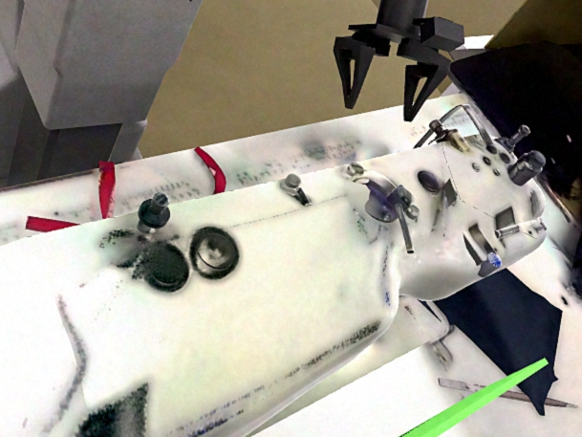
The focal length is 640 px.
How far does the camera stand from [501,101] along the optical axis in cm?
118.6

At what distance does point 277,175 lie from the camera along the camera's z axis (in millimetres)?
856

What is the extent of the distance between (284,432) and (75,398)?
0.35 m

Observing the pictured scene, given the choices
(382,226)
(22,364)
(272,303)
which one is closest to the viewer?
(22,364)

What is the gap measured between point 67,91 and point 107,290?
1.938 ft

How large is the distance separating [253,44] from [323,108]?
1.118ft

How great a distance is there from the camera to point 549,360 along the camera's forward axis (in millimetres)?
883

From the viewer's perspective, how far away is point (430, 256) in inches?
21.75

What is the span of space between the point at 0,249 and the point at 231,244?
0.467 ft

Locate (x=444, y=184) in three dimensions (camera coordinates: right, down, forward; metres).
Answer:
(0.138, -0.031, 0.578)

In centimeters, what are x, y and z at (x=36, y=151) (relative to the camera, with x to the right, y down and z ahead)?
(-41.7, -11.0, 104.4)

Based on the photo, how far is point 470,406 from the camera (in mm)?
88

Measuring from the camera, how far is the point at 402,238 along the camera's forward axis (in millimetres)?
524

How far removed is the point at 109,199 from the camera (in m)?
0.71

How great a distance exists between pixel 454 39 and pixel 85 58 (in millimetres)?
475

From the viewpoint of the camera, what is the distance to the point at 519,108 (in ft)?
3.90

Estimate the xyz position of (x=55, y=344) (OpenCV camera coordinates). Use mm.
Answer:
(-126, 67, 343)

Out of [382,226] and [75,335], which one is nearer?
[75,335]

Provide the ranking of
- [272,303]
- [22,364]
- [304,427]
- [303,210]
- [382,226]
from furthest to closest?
[304,427] > [382,226] > [303,210] > [272,303] > [22,364]

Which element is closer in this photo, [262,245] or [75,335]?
[75,335]

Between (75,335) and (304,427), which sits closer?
(75,335)

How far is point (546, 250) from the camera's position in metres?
1.04

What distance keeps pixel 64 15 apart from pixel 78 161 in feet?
1.09
